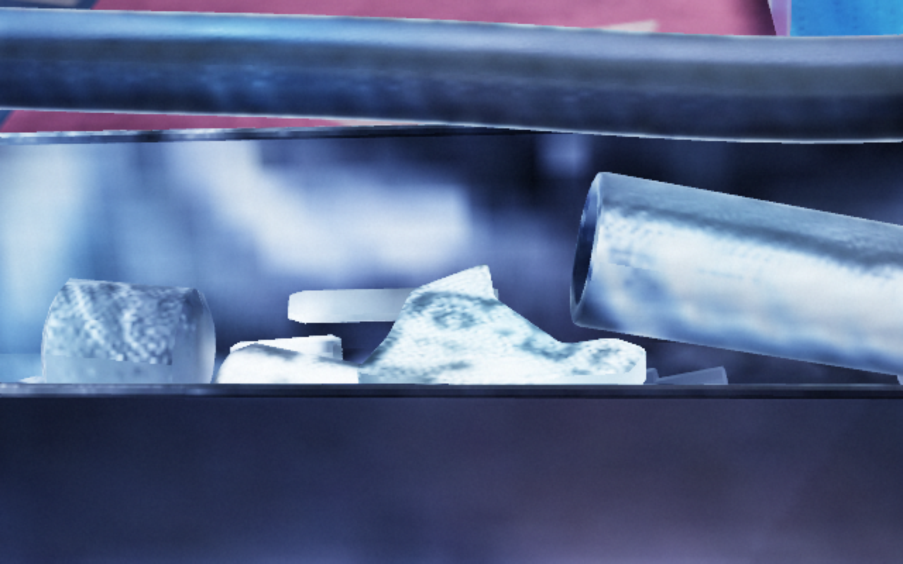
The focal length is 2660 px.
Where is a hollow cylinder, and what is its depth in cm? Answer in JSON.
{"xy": [826, 305], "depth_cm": 51.2}
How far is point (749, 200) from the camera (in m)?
0.521
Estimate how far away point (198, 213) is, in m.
0.543
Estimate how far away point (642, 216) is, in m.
0.511
